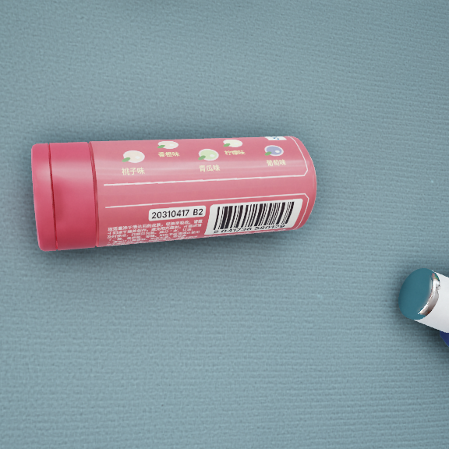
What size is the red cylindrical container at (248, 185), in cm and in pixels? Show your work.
Real span: about 7.2 cm
Edges: (96, 194), (316, 177)
Span in pixels = sqrt((316 - 96)^2 + (194 - 177)^2) = 221 px
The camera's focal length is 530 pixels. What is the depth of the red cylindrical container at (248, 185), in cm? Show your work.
Depth = focal length * real span / span in pixels = 530 * 7.2 / 221 = 17.3 cm
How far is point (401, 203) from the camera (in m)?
0.220
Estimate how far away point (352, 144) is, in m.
0.217
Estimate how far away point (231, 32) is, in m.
0.207
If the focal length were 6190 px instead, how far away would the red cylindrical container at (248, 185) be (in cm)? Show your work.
Depth = focal length * real span / span in pixels = 6190 * 7.2 / 221 = 201.7 cm
